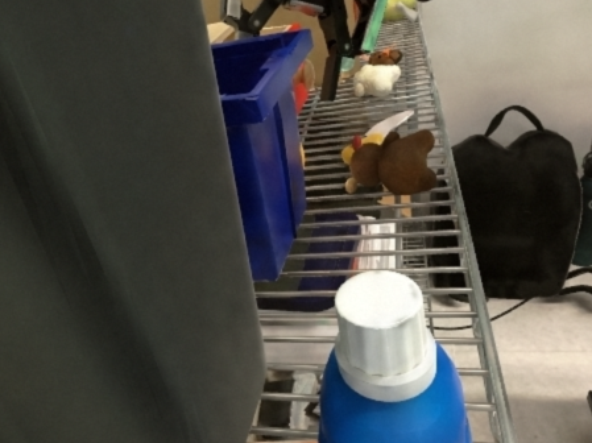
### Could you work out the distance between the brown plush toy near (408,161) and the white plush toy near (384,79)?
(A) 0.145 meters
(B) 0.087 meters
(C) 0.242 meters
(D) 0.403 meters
C

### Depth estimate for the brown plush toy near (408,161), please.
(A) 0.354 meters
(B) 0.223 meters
A

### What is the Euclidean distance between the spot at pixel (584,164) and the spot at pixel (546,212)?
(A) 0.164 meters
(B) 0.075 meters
A

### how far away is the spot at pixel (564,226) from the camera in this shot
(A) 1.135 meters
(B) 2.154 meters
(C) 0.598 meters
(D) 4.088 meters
A

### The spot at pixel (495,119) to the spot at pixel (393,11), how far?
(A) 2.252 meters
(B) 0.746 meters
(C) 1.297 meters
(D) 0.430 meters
D

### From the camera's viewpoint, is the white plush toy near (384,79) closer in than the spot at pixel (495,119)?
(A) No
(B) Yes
B

